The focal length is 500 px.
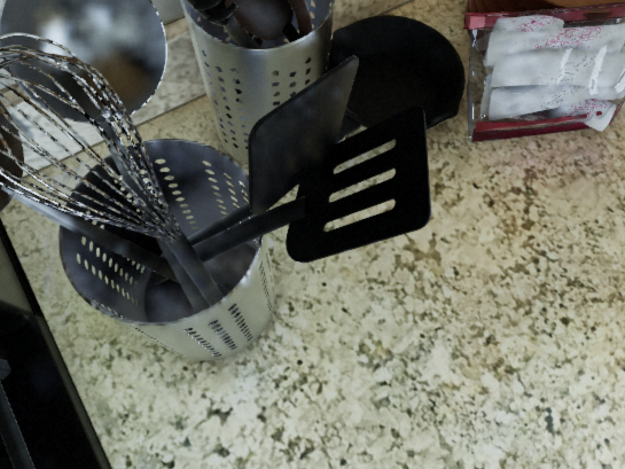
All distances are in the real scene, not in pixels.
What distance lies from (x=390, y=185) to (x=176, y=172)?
0.190 meters

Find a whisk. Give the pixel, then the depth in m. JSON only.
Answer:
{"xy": [178, 236], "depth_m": 0.332}

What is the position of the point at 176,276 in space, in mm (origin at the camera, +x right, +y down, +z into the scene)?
(-103, 32, 384)

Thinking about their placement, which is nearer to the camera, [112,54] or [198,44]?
[112,54]

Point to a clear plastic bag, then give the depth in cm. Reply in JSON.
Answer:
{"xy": [594, 45], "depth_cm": 46.6}

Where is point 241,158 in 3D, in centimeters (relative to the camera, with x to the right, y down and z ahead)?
(-7.1, -7.7, 51.3)

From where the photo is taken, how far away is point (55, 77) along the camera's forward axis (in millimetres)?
299

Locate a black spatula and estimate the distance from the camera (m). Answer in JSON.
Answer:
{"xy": [299, 124], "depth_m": 0.215}

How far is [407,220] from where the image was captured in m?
0.222

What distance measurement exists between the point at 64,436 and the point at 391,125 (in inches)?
14.39

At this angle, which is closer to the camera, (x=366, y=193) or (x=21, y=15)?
(x=366, y=193)

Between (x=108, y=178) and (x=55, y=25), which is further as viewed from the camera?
(x=108, y=178)

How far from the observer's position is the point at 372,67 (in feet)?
1.851

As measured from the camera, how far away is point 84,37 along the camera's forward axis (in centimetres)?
30.6

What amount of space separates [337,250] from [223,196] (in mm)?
179

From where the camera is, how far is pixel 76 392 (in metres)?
0.456

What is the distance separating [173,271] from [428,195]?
0.226 metres

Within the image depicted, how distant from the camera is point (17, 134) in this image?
0.925 feet

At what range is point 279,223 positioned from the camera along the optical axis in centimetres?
27.8

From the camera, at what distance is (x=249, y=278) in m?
0.306
